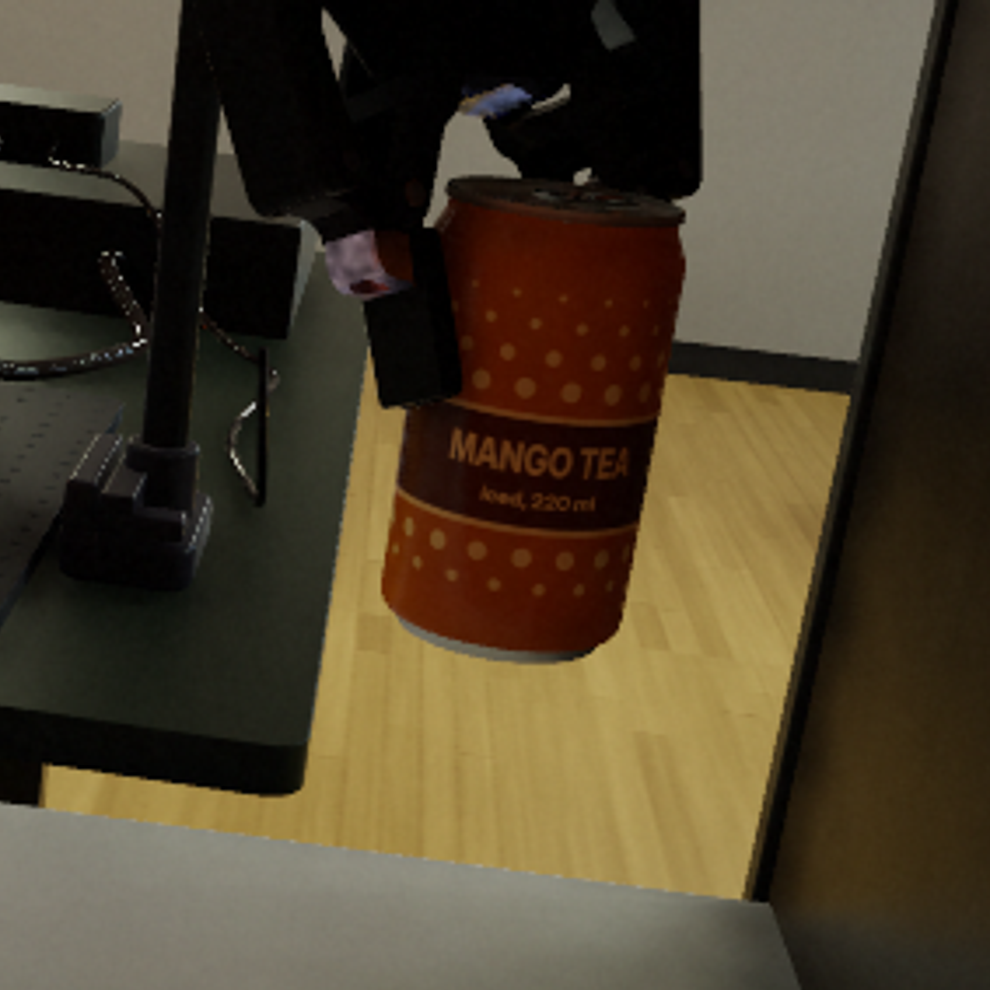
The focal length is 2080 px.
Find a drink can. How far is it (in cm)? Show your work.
Position in the image: (470, 519)
Edge pixels: (493, 660), (570, 181)
Span in the image = sqrt((570 - 493)**2 + (660 - 181)**2) = 485 px
Physical span ~ 10.7 cm
Distance = focal length * physical span / span in the image = 2080 * 10.7 / 485 = 45.9 cm
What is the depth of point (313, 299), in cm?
180.1
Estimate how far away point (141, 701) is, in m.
0.928
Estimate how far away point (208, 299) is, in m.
1.629
